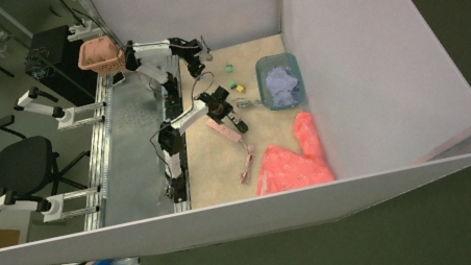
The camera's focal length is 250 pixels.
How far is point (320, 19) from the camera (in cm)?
91.3
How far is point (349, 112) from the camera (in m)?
0.835
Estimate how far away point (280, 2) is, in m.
1.512
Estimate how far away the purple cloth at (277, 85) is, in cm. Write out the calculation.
Real span: about 18.2 cm
Edge pixels: (266, 87), (298, 83)
Span in pixels = sqrt((298 - 266)^2 + (87 - 83)^2) = 32 px
Distance = focal length * real span / span in pixels = 250 * 18.2 / 32 = 142.2 cm
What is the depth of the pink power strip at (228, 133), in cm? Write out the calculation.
Real span: about 24.4 cm
Edge pixels: (207, 121), (242, 141)
Span in pixels = sqrt((242 - 207)^2 + (141 - 121)^2) = 40 px
Distance = focal length * real span / span in pixels = 250 * 24.4 / 40 = 152.5 cm
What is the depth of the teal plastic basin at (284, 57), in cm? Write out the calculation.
Real span: about 25.6 cm
Edge pixels: (258, 86), (302, 77)
Span in pixels = sqrt((302 - 258)^2 + (86 - 77)^2) = 45 px
Distance = focal length * real span / span in pixels = 250 * 25.6 / 45 = 142.2 cm
